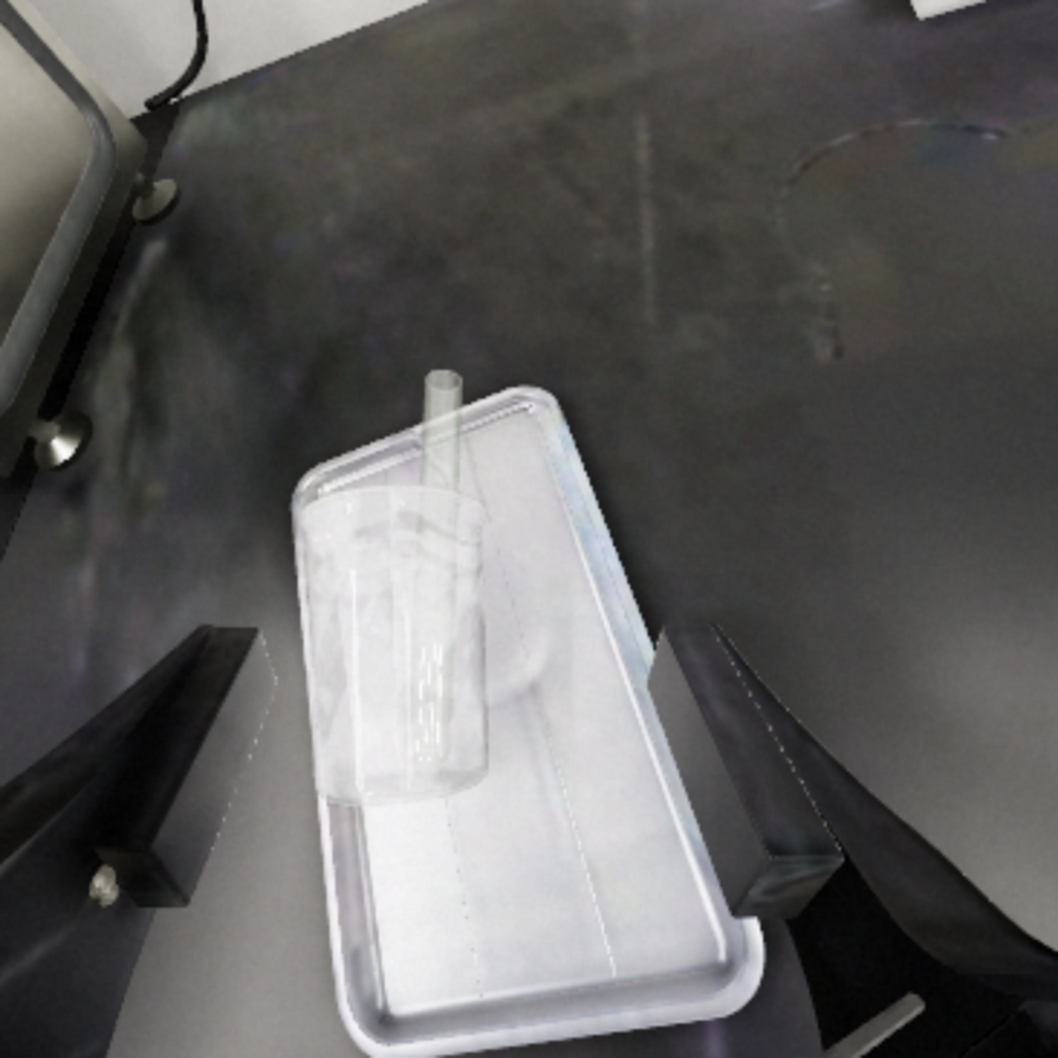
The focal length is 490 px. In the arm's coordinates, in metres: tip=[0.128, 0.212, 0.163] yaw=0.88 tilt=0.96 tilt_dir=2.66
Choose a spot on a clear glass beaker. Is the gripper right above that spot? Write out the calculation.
Clear glass beaker: at (365, 729)
Going straight down, the gripper lands at: (541, 680)
Error right in the image ~ -0.046 m
Error up in the image ~ -0.017 m
Image right, in the arm's axes = (cos(yaw), sin(yaw)) = (cos(0.88), sin(0.88)) = (0.637, 0.771)
Image up, in the arm's axes = (-sin(yaw), cos(yaw)) = (-0.771, 0.637)
Move = error right * image right + error up * image up = -0.046 * (0.637, 0.771) + (-0.017) * (-0.771, 0.637) = (-0.016, -0.046) m
Target = tip + move = (0.128, 0.212) + (-0.016, -0.046) = (0.112, 0.166) m
Length of the move = sqrt((-0.016)**2 + (-0.046)**2) = 0.049 m
Lined up (within 0.02 m)? 0.049 >= 0.02, so no
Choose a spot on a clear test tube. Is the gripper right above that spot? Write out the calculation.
Clear test tube: at (440, 388)
Going straight down, the gripper lands at: (541, 680)
Error right in the image ~ -0.036 m
Error up in the image ~ 0.135 m
Image right, in the arm's axes = (cos(yaw), sin(yaw)) = (cos(0.88), sin(0.88)) = (0.637, 0.771)
Image up, in the arm's axes = (-sin(yaw), cos(yaw)) = (-0.771, 0.637)
Move = error right * image right + error up * image up = -0.036 * (0.637, 0.771) + 0.135 * (-0.771, 0.637) = (-0.127, 0.058) m
Target = tip + move = (0.128, 0.212) + (-0.127, 0.058) = (0.001, 0.270) m
Length of the move = sqrt((-0.127)**2 + 0.058**2) = 0.140 m
Lined up (within 0.02 m)? 0.140 >= 0.02, so no
